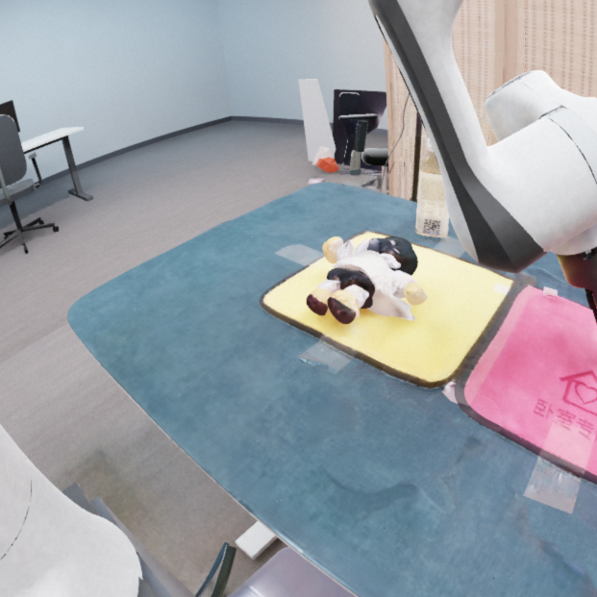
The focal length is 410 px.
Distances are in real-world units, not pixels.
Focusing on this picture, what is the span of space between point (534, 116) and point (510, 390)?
28.3cm

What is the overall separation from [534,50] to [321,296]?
107.1 cm

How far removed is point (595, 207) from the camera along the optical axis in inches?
9.41

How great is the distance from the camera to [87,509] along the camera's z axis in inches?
11.76

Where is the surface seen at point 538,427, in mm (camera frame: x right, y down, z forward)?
(249, 130, 356)

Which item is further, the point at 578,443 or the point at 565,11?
the point at 565,11

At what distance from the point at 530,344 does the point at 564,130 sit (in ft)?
0.994

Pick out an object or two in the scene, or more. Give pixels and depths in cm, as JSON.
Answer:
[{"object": "pink mat", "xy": [532, 353], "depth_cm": 44.5}]

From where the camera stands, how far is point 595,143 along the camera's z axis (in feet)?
0.727

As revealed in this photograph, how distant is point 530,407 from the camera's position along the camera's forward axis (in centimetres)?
37.9

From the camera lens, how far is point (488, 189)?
25.7 cm

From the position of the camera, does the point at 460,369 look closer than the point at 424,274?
Yes

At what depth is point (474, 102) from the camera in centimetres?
116.4

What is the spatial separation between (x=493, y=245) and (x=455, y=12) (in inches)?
6.38

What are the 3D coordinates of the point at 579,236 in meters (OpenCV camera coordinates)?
(0.275, -0.062, 0.332)

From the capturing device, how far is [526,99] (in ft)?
0.931

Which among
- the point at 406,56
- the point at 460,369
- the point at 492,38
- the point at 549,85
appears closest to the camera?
the point at 406,56

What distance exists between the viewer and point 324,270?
63.1 centimetres
